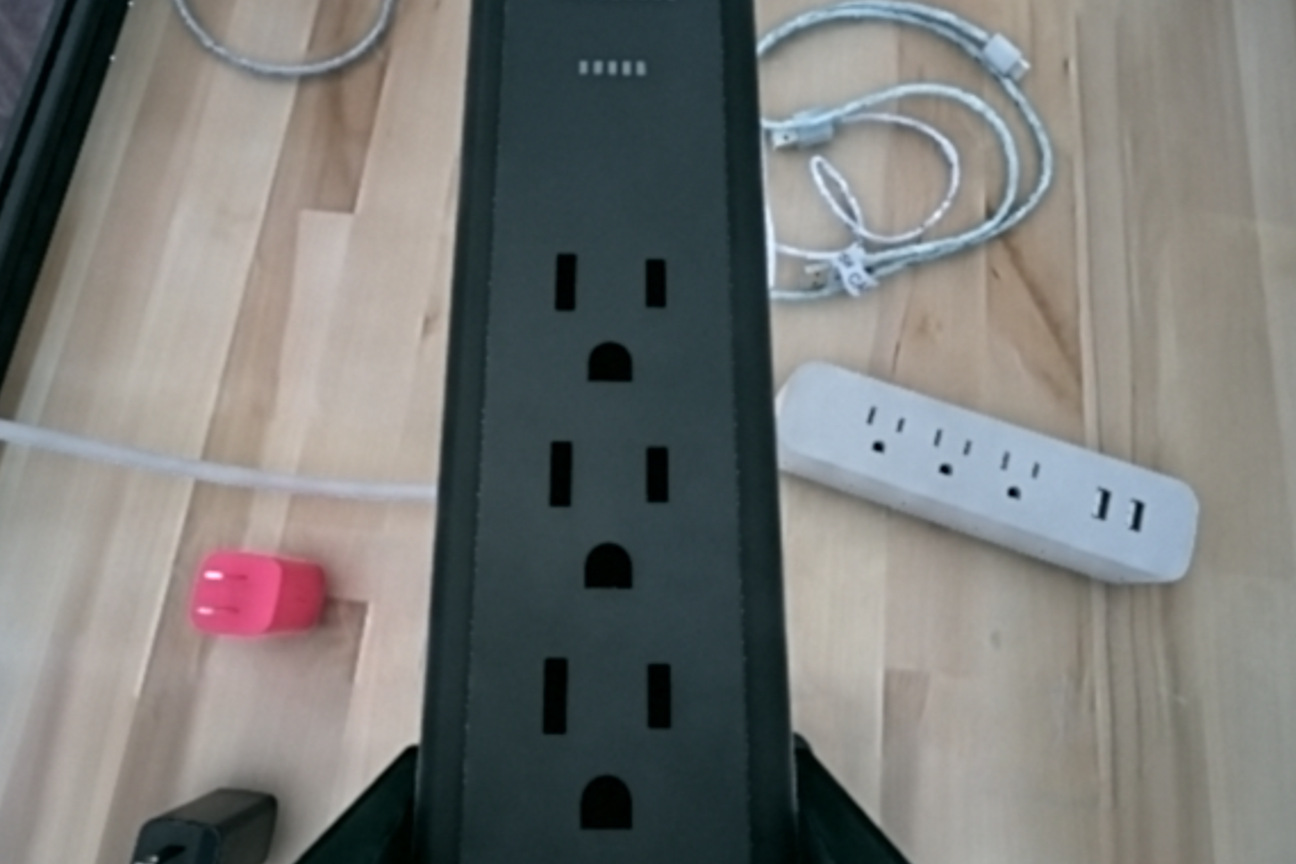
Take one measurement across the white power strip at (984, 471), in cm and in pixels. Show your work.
Physical size ≈ 5.0 cm
Endpoints: (965, 531), (1002, 421)
Apparent size = √((1002 − 965)² + (531 − 421)²) = 116 px
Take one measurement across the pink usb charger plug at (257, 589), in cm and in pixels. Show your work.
Physical size ≈ 3.1 cm
Endpoints: (252, 636), (262, 555)
Apparent size = √((262 − 252)² + (636 − 555)²) = 82 px
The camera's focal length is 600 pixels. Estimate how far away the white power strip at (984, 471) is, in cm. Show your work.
Depth = focal length × physical size ÷ apparent size = 600 × 5.0 ÷ 116 = 25.9 cm
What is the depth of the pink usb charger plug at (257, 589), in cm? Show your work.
Depth = focal length × physical size ÷ apparent size = 600 × 3.1 ÷ 82 = 22.7 cm
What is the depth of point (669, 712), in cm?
7.3
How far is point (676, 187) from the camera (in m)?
0.089
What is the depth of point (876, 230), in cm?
30.9
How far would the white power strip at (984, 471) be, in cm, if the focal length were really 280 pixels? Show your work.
Depth = focal length × physical size ÷ apparent size = 280 × 5.0 ÷ 116 = 12.1 cm
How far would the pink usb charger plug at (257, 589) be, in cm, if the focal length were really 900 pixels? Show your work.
Depth = focal length × physical size ÷ apparent size = 900 × 3.1 ÷ 82 = 34.0 cm
